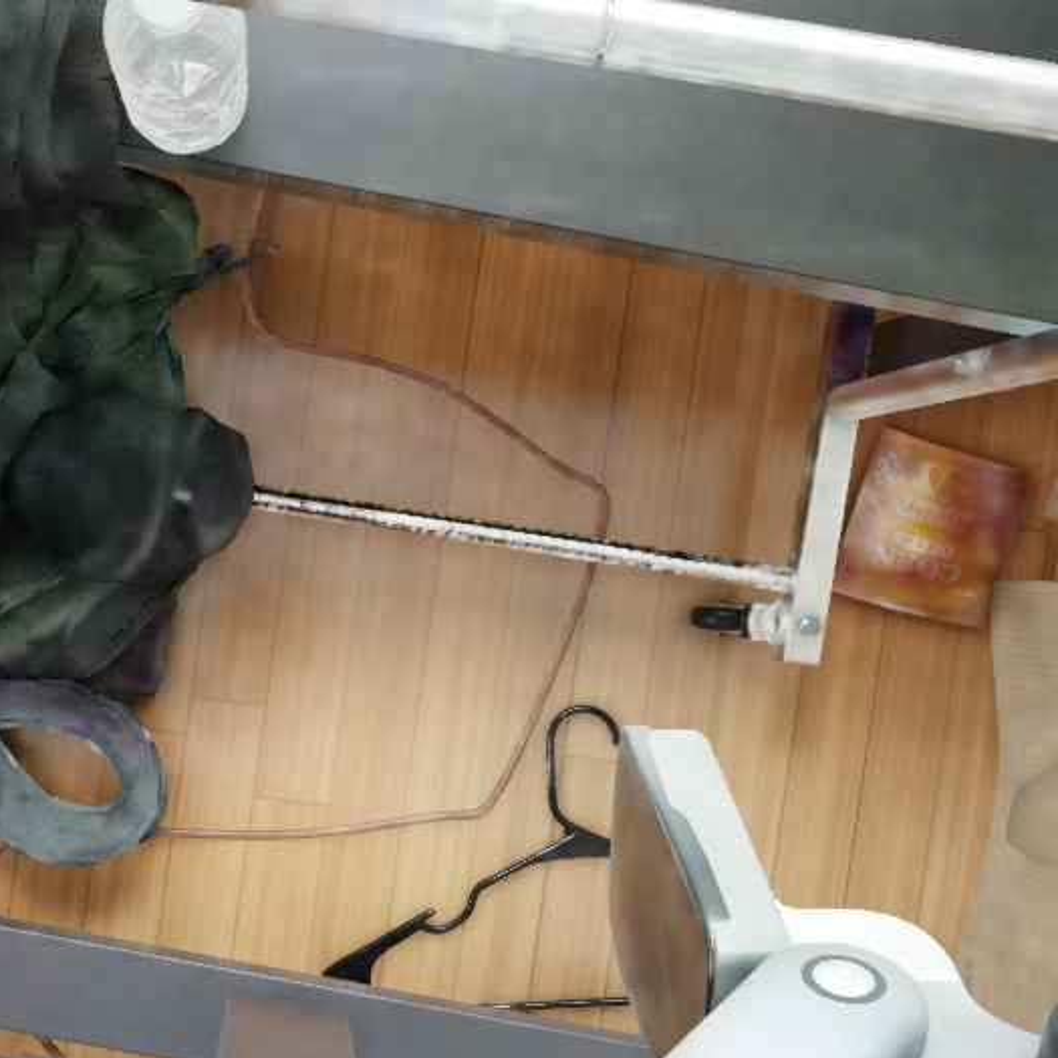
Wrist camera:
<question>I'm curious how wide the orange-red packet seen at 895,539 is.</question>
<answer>0.12 metres.</answer>
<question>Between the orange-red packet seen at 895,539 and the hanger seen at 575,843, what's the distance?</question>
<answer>0.33 metres.</answer>
